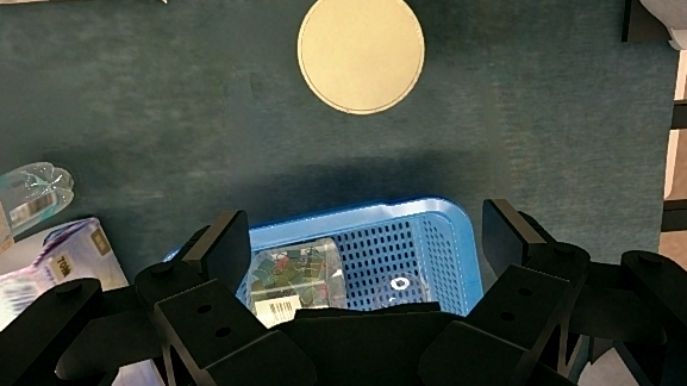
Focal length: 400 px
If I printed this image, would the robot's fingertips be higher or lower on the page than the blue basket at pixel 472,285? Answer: Higher.
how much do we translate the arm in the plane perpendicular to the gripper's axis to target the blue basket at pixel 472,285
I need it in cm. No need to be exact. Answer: 9 centimeters to the right, 13 centimeters down.
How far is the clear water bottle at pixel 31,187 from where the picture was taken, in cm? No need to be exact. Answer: 35 centimeters.
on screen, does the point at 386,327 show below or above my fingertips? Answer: Below.
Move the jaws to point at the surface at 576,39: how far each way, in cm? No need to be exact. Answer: 21 centimeters to the right, 7 centimeters up.
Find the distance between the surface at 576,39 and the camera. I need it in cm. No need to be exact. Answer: 40 centimeters.
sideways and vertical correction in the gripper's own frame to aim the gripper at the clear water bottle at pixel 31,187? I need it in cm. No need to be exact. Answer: 29 centimeters to the left, 5 centimeters down.
